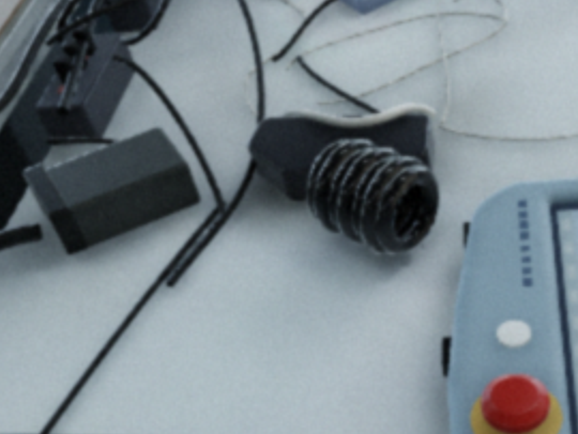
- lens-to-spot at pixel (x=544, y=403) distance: 446 millimeters
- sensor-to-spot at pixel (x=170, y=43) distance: 864 millimeters
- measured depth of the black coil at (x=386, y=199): 574 millimeters
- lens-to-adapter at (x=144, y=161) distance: 685 millimeters
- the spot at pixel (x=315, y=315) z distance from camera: 592 millimeters
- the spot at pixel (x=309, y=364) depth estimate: 564 millimeters
